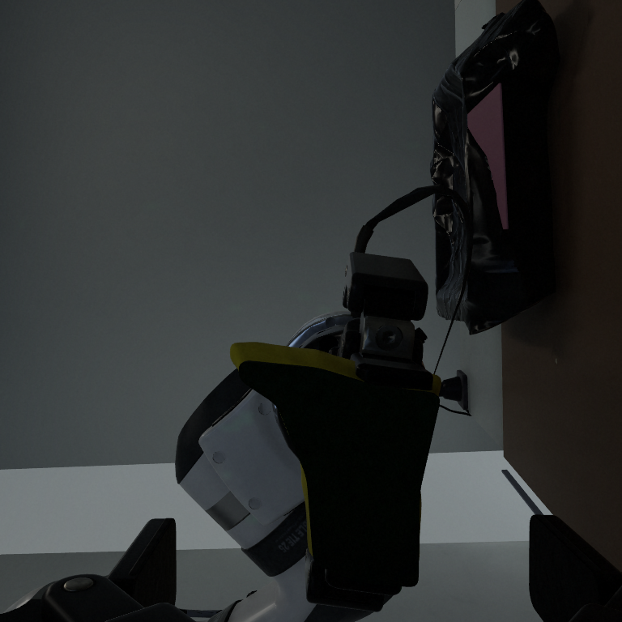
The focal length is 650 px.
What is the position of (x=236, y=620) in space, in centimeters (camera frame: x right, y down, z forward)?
(-5.3, 22.2, 46.3)

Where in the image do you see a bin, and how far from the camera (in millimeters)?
(479, 98), 740 millimeters

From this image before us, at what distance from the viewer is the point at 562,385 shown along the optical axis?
0.76 m

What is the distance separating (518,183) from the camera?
2.452 feet

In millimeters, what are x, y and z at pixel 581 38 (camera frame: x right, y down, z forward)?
(279, -281, 667)

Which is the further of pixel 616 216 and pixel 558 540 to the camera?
pixel 616 216

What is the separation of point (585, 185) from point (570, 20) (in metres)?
0.18

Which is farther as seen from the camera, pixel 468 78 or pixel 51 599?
pixel 468 78

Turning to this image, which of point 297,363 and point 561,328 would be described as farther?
point 561,328

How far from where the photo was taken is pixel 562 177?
0.73 metres

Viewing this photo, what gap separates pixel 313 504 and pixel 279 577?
28.3cm

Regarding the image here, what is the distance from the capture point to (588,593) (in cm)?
12.2

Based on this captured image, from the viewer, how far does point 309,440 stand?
0.17m

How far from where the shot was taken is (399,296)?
224 millimetres

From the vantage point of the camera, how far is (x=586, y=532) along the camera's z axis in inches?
27.87

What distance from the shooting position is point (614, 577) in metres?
0.12

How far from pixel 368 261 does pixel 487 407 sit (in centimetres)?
93.4

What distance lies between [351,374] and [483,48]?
658 mm
